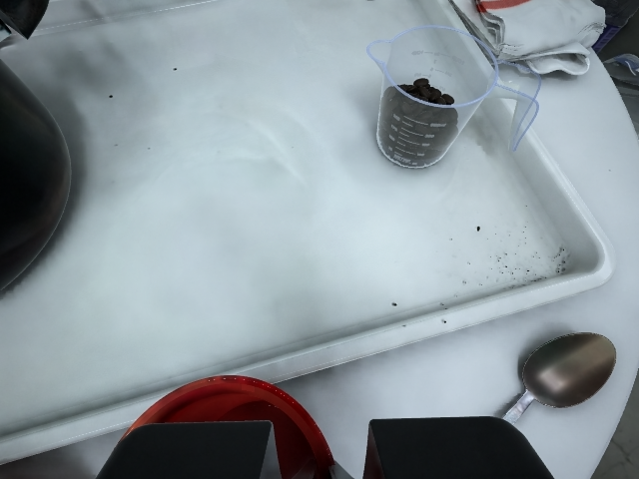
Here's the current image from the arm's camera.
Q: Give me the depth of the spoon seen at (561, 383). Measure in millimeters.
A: 237
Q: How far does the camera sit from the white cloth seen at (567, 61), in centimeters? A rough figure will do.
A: 36
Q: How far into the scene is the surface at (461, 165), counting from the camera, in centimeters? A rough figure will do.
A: 31
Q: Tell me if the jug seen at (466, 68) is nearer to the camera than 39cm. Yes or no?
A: yes
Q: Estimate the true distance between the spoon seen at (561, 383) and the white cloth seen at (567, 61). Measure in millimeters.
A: 325
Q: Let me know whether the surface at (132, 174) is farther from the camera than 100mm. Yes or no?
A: yes
